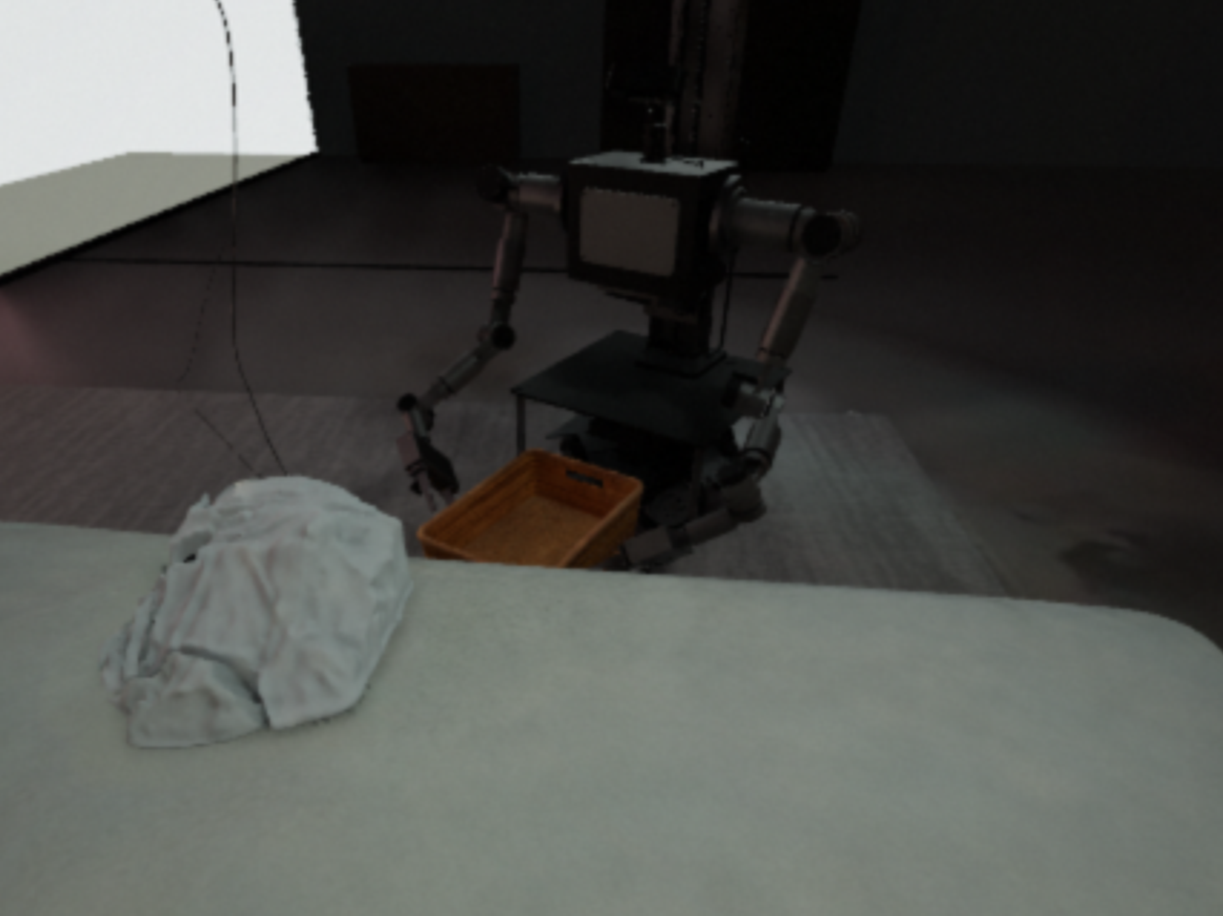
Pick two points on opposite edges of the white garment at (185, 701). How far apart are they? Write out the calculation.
True size ≈ 9.3 cm
Edges: (178, 652), (192, 746)
Size in pixels = √((192 − 178)² + (746 − 652)²) = 95 px
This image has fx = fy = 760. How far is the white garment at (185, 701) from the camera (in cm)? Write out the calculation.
Distance = focal length × true size ÷ size in pixels = 760 × 9.3 ÷ 95 = 74.4 cm
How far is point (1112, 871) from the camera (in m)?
0.603
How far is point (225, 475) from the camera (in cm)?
210.6
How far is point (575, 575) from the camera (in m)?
0.974
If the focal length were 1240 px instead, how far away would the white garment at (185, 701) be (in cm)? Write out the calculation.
Distance = focal length × true size ÷ size in pixels = 1240 × 9.3 ÷ 95 = 121.4 cm
